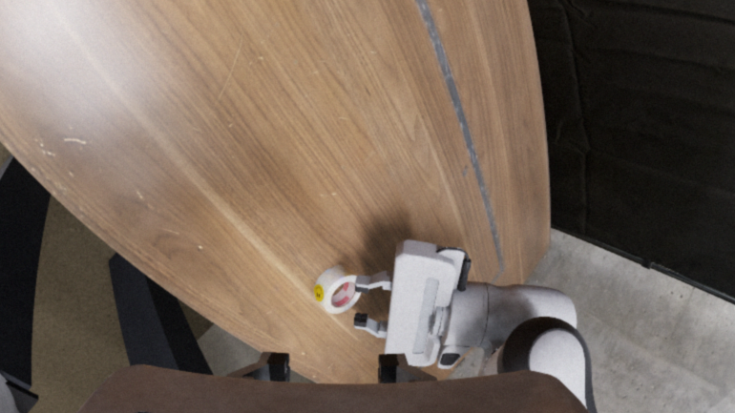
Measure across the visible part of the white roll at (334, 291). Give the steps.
Real size: about 6.4 cm
Edges: (321, 305), (354, 272)
Size in pixels = sqrt((354 - 321)^2 + (305 - 272)^2) = 47 px
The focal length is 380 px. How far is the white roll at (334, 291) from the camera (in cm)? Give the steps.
Distance from the camera = focal length * real size / size in pixels = 380 * 6.4 / 47 = 51.7 cm
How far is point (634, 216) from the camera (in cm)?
79.3
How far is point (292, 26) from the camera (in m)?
0.364
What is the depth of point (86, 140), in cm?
27.9
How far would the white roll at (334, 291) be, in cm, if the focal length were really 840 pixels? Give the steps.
Distance from the camera = focal length * real size / size in pixels = 840 * 6.4 / 47 = 114.4 cm
